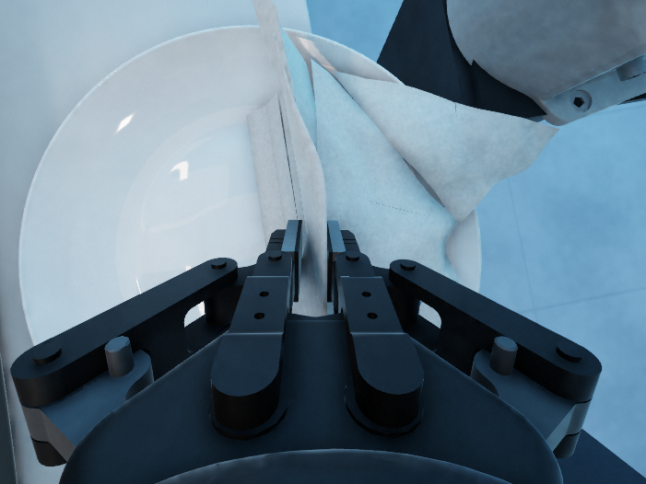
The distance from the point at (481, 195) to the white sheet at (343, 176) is 0.08 metres.
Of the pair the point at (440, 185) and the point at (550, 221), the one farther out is the point at (550, 221).
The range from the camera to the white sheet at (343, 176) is 0.17 metres.
